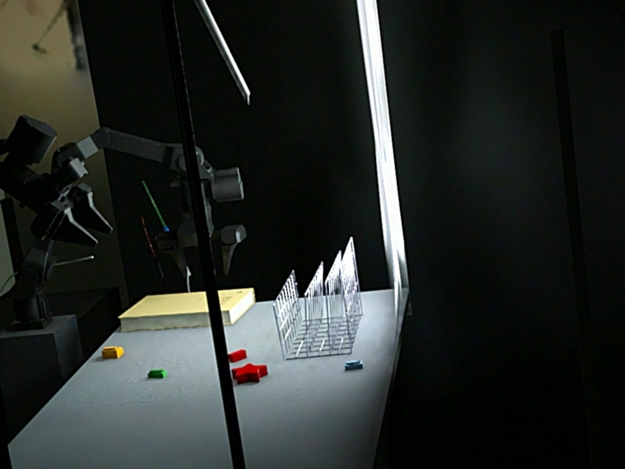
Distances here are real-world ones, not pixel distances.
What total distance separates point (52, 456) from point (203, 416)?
24.1 centimetres

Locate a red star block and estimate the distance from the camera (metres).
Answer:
[248,373], 2.083 metres

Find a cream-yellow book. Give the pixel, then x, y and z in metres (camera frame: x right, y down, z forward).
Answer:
(169, 314), at (-0.287, 0.161, 2.491)

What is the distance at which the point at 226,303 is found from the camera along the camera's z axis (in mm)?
2507

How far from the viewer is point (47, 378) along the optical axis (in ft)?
8.607

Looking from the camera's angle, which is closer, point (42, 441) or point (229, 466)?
point (229, 466)

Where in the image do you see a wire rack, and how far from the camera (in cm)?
(353, 291), 231.5 cm

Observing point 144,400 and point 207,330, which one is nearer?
point 144,400

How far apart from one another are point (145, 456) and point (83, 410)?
0.288 metres

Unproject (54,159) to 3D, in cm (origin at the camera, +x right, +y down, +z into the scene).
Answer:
(-53.6, -15.5, 256.7)

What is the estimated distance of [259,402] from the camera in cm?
197.8

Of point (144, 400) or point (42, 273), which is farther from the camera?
point (42, 273)

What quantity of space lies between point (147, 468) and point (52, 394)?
92.2cm

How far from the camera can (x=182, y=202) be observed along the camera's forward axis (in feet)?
8.542

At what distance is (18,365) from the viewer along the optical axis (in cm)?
262.6

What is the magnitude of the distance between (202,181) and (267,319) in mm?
338

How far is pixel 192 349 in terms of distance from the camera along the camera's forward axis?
233.2cm

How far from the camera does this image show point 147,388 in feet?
6.998

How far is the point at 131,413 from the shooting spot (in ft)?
6.606

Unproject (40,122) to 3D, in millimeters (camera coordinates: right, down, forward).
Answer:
(-456, -188, 2076)
